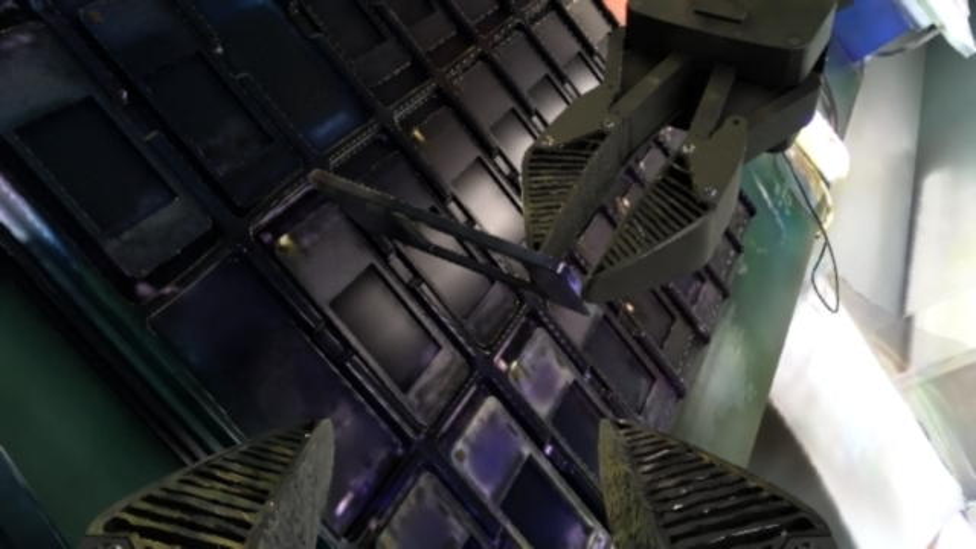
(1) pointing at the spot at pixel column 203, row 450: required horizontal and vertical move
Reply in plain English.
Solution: Move the gripper 10.6 cm left and 10.0 cm down.
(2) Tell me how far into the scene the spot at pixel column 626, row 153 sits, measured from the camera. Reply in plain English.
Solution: Depth: 38.9 cm.
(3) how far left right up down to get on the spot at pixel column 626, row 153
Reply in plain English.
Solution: 6.1 cm right and 0.1 cm up to line up with the spot at pixel column 626, row 153.
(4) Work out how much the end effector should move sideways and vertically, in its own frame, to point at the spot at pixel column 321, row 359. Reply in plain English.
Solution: The sideways and vertical offset from the gripper's axis to the spot at pixel column 321, row 359 is 6.8 cm left and 8.9 cm down.
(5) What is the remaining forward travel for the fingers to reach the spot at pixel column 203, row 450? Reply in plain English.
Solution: Around 14.9 cm to go.
